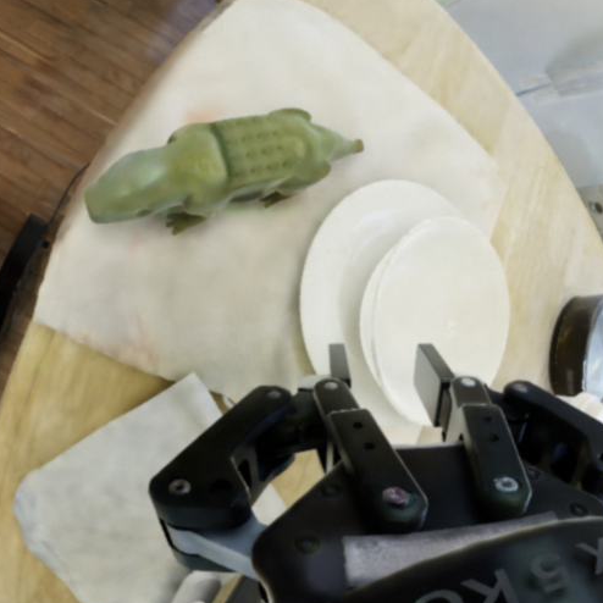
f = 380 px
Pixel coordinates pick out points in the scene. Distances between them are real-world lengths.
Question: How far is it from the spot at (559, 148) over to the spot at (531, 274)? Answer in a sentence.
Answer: In the real scene, the spot at (559, 148) and the spot at (531, 274) are separated by 49.0 inches, point to point.

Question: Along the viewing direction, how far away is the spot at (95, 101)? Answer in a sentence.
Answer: The scene depth at the spot at (95, 101) is 36.3 inches.

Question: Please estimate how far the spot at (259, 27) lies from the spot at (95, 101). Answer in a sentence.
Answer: The spot at (259, 27) and the spot at (95, 101) sit about 39.5 inches from each other.

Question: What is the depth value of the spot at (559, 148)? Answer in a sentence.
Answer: From the lens, the spot at (559, 148) is about 45.9 inches away.

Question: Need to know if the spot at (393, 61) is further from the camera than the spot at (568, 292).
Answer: No.

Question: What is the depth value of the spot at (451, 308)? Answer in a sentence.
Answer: The scene depth at the spot at (451, 308) is 11.1 inches.

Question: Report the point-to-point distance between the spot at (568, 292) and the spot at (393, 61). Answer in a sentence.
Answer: Measured point to point, the spot at (568, 292) and the spot at (393, 61) are 13.5 inches apart.

